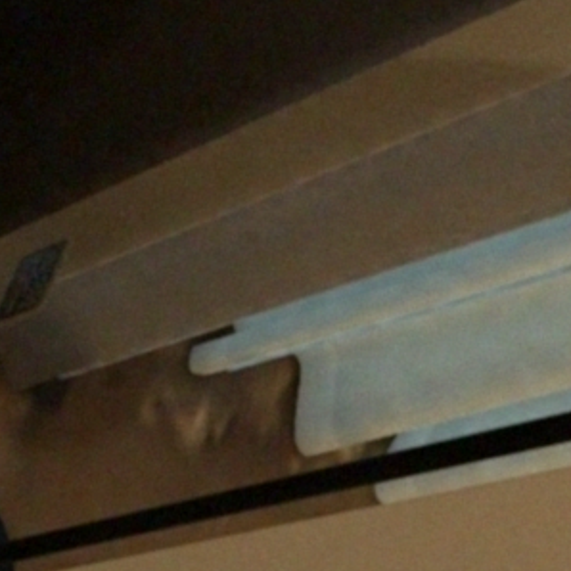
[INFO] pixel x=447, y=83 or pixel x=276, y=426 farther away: pixel x=276, y=426
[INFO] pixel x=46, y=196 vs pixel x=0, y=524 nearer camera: pixel x=46, y=196
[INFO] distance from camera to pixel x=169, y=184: 2.18 m
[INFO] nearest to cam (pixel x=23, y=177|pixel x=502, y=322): pixel x=23, y=177
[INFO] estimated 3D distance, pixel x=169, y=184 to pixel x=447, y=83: 0.39 m
